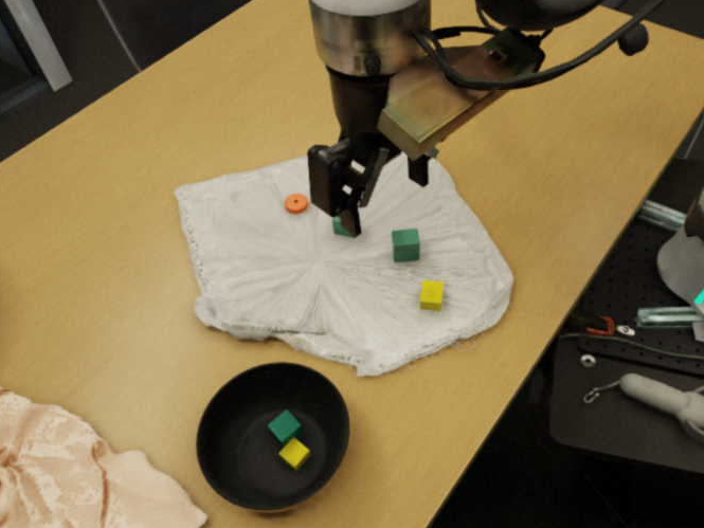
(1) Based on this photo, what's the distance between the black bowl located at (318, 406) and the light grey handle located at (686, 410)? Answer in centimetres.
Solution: around 48.7 centimetres
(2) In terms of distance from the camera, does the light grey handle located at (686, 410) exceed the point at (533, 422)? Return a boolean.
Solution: false
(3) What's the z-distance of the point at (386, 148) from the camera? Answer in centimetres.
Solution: around 52.2 centimetres
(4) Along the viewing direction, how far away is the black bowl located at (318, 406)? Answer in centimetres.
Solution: around 75.6 centimetres
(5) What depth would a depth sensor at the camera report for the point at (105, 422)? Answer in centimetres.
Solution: around 78.6 centimetres
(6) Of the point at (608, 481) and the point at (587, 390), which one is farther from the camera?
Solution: the point at (608, 481)
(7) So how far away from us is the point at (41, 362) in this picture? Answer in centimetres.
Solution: around 84.4 centimetres
